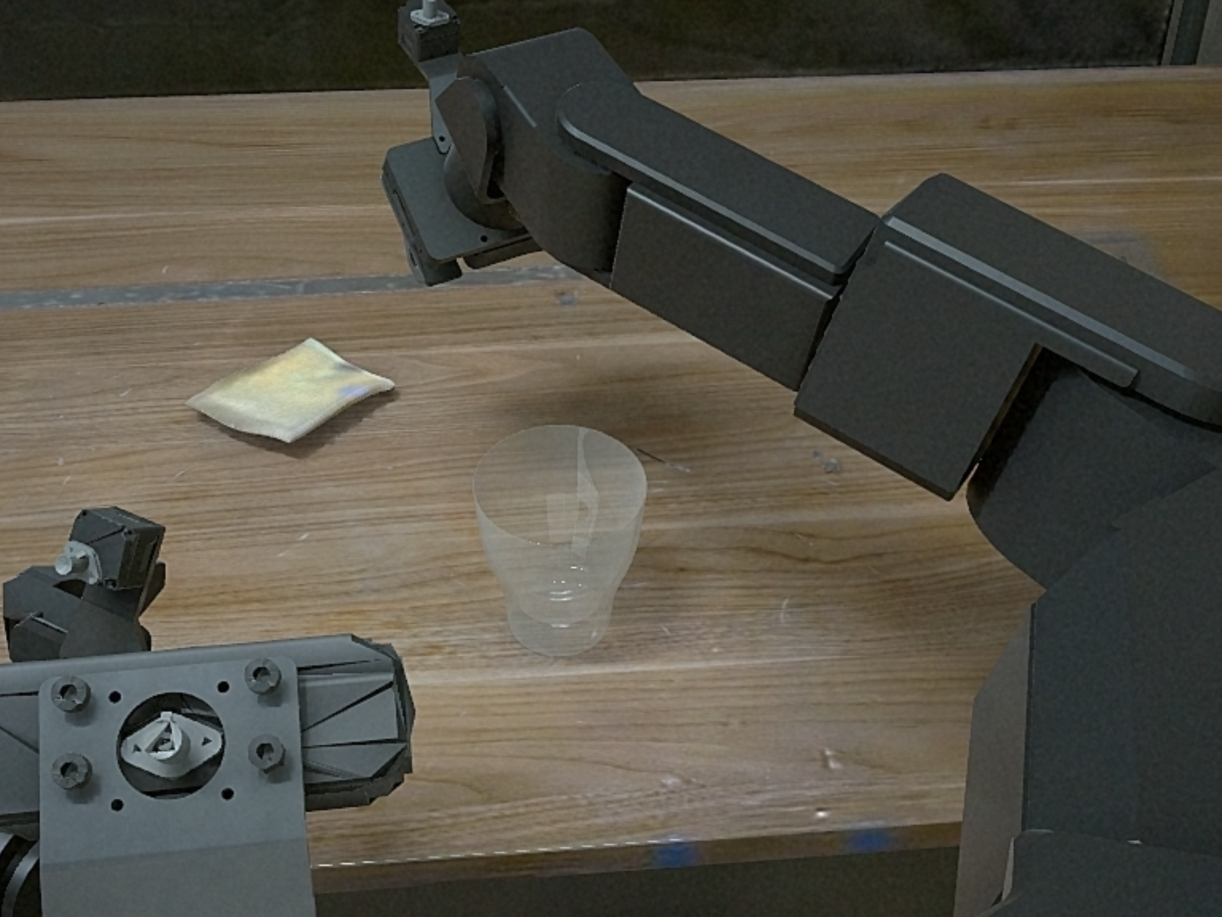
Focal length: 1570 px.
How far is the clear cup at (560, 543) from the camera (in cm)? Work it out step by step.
True size ≈ 12.6 cm
Endpoints: (560, 425), (560, 655)
Apparent size = 655 - 425 = 230 px
Distance = focal length · true size / apparent size = 1570 · 12.6 / 230 = 86.0 cm
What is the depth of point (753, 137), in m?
1.255
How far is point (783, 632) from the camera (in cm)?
87.7
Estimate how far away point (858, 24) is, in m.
1.324
